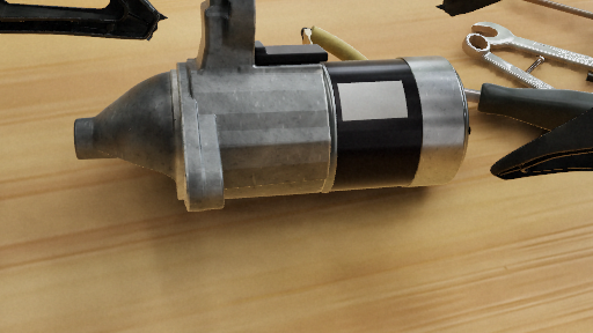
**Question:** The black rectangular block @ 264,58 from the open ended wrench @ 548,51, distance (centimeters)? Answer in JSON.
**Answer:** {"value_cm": 24.1}

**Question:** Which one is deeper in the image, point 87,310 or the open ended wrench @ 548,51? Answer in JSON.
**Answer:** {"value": "open ended wrench @ 548,51"}

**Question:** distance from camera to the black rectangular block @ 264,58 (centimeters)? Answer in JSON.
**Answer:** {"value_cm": 34.1}

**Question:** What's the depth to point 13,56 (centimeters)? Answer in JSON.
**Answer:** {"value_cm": 45.3}

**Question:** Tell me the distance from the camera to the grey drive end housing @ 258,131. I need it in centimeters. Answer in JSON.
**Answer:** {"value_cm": 32.8}

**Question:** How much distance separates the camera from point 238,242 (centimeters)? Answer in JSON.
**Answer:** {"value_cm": 35.9}

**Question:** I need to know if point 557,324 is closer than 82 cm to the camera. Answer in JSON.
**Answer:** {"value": true}

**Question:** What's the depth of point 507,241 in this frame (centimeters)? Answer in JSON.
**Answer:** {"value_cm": 37.1}

